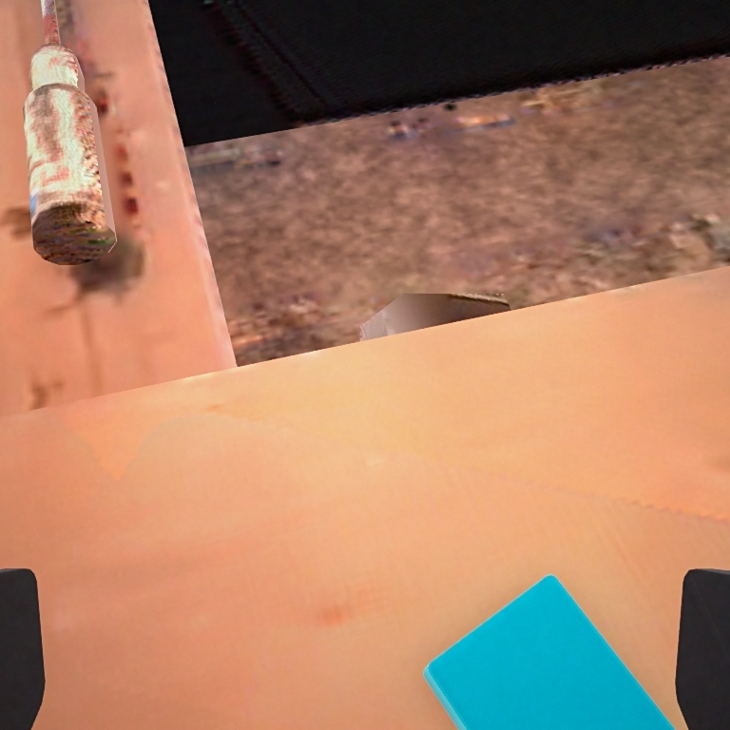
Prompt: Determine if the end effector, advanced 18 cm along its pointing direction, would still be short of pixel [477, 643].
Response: No

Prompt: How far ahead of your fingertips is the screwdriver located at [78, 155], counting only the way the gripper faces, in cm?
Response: 20.8 cm

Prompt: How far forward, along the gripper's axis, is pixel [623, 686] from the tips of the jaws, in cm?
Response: 9.2 cm

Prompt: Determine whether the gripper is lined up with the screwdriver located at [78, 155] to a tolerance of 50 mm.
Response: No

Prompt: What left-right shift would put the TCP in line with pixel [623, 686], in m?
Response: 0.063 m right

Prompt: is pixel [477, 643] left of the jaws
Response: No

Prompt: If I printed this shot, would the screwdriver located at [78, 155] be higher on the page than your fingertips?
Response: Yes

